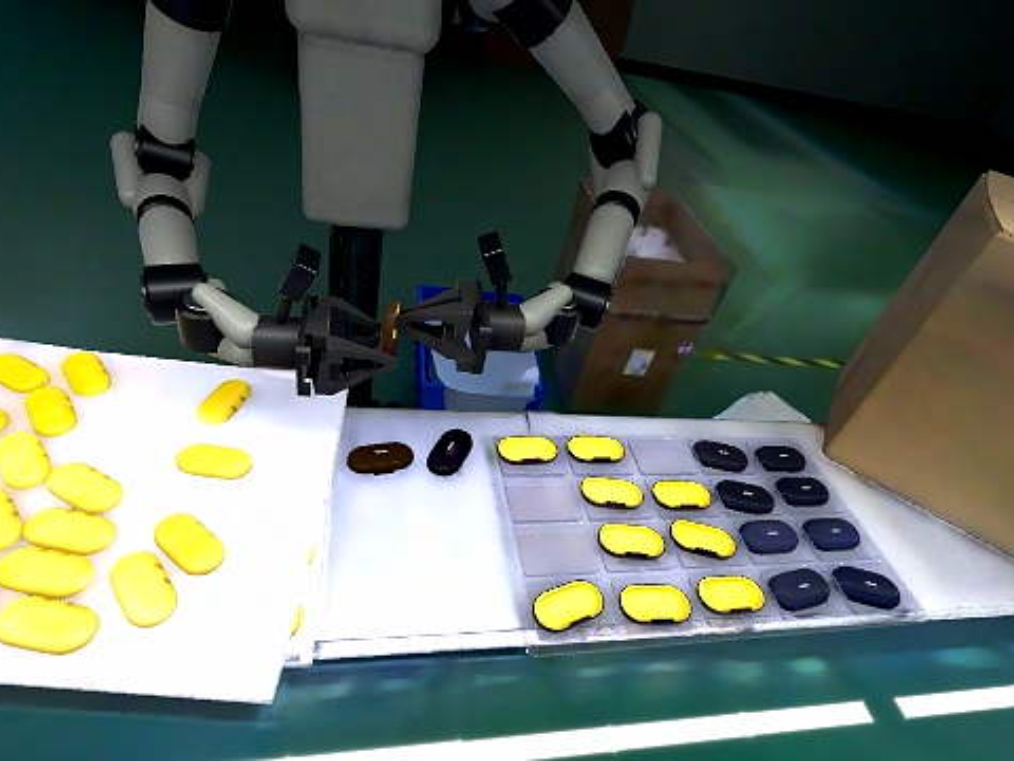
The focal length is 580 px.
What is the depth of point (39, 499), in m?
0.59
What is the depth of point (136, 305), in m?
2.07
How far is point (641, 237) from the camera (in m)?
2.10
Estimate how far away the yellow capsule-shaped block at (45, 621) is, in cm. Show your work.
True span: about 4.5 cm
Opposite edges: (39, 652), (50, 598)
Span in the image = sqrt((50 - 39)^2 + (652 - 598)^2) = 55 px
Depth = focal length * true span / span in the image = 580 * 4.5 / 55 = 47.5 cm
